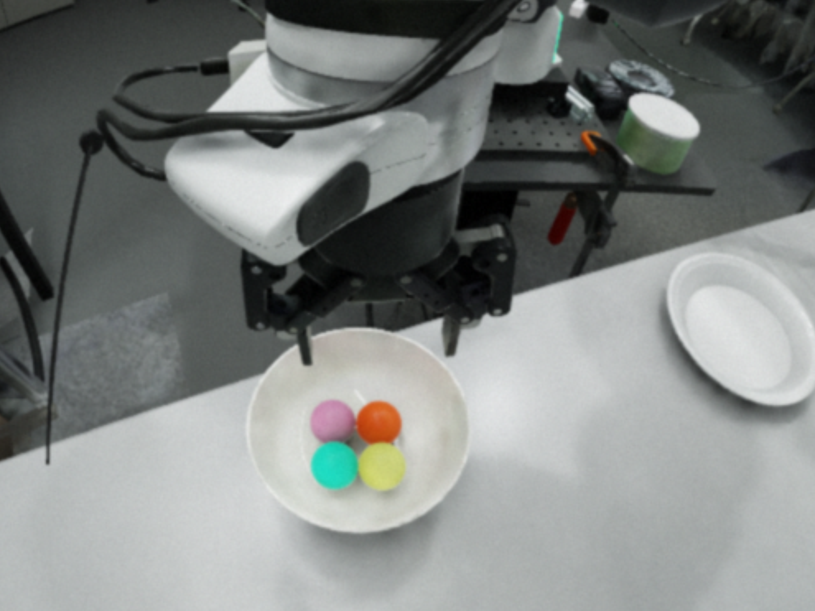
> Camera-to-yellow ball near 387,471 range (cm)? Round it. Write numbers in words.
Forty-five centimetres
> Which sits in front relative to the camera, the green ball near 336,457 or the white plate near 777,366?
The green ball
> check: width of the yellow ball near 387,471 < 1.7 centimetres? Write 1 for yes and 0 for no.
0
